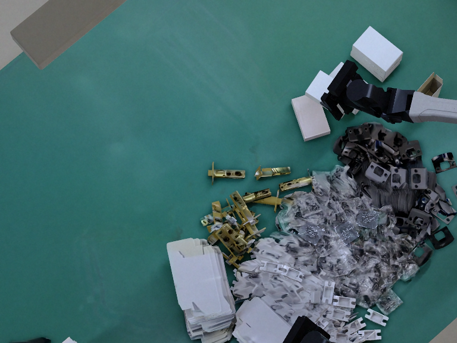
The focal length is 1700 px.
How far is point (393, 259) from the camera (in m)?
4.345
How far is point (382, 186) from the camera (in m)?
4.401
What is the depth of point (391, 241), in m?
4.367
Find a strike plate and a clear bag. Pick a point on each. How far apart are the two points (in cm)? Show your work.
Strike plate: at (427, 252), depth ≈ 436.7 cm
Clear bag: at (351, 234), depth ≈ 434.0 cm
Offset in the image plane ≈ 20.2 cm
Depth offset = 436.7 − 434.0 = 2.7 cm
Straight-line distance = √(offset in the image plane² + depth offset²) = √(20.2² + 2.7²) = 20.4 cm
